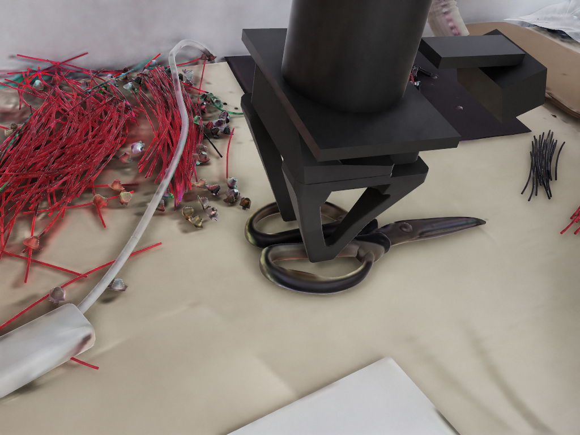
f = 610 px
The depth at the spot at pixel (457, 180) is 42 cm.
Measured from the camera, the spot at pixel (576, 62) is 57 cm away.
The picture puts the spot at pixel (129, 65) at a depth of 46 cm.
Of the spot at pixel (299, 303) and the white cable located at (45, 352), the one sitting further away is the spot at pixel (299, 303).
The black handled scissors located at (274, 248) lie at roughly 32 cm from the camera.
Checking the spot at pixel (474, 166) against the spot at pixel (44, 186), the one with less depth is the spot at pixel (44, 186).
